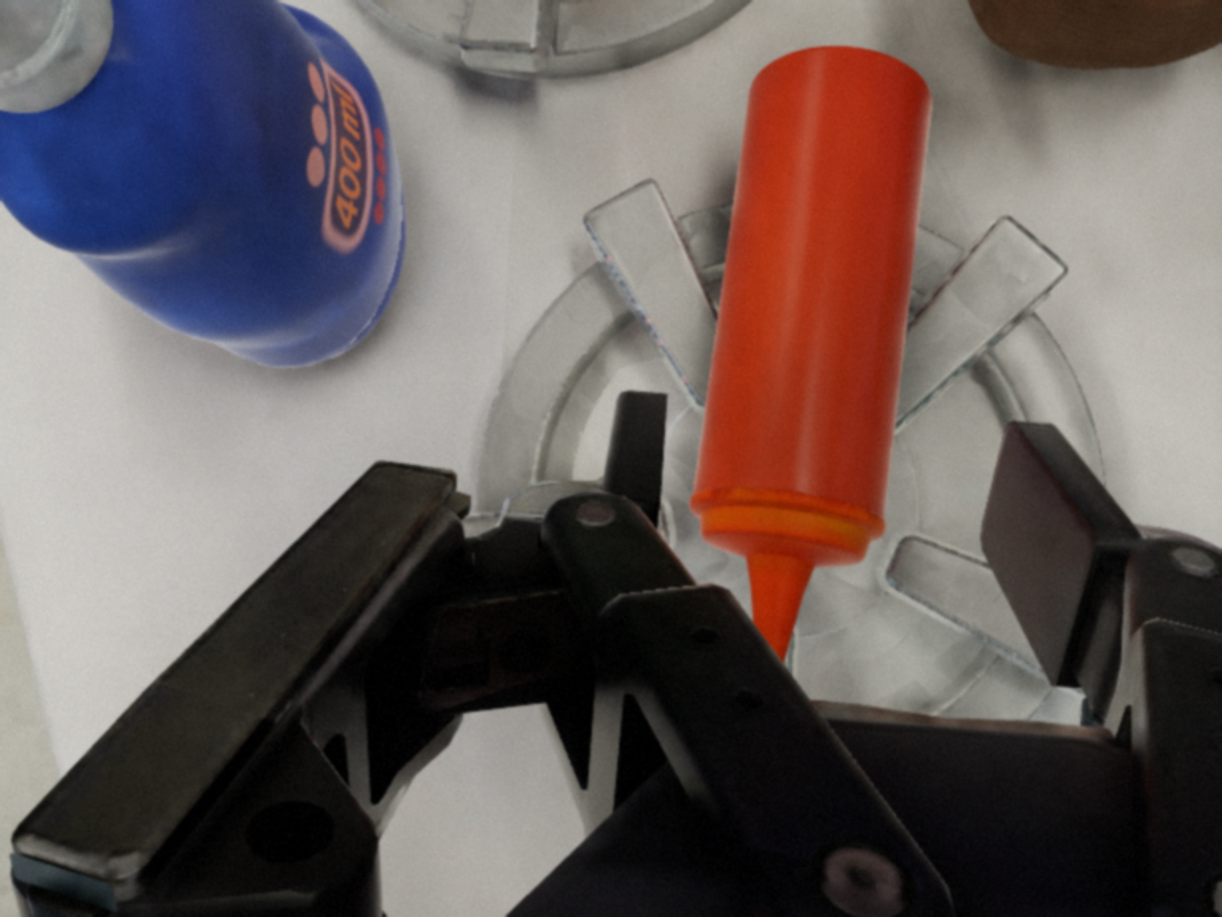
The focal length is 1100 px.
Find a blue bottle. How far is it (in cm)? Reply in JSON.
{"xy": [233, 142], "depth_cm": 17.0}
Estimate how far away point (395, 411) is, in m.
0.25
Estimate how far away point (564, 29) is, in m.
0.24
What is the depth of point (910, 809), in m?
0.09
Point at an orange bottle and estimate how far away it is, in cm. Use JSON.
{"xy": [790, 419], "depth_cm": 18.4}
